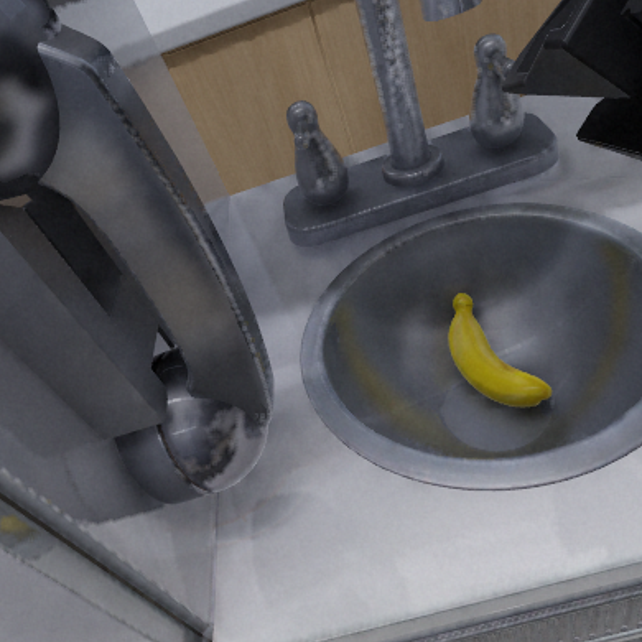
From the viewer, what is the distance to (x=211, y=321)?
139mm

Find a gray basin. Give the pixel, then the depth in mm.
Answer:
[601, 364], 247 mm

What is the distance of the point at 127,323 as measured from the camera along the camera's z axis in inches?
5.68

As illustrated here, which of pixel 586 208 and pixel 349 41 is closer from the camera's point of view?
pixel 586 208

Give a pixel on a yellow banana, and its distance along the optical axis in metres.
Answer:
(494, 381), 0.258 metres

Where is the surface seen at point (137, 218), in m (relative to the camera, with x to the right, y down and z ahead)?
(-0.038, -0.021, 0.120)

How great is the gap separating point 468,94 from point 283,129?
27.2 cm

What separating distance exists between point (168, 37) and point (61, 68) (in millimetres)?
716

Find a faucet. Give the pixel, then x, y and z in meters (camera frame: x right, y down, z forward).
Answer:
(458, 178), at (0.072, -0.074, 0.292)

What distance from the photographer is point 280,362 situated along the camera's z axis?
0.818 ft

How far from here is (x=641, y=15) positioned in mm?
96

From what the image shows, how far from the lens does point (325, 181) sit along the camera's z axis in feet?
0.98

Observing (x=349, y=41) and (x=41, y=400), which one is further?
(x=349, y=41)

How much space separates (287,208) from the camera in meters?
0.33

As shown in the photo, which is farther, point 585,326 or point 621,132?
point 585,326

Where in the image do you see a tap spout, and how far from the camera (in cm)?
[389,86], 27.2 cm

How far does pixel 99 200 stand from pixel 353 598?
5.12 inches

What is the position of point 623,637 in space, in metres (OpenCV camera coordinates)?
(0.108, 0.113, 0.188)

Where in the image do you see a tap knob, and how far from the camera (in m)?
(499, 125), 0.287 m

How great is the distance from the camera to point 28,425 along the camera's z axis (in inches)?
4.90

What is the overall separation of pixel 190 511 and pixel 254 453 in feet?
0.13

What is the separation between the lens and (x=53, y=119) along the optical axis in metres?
0.10
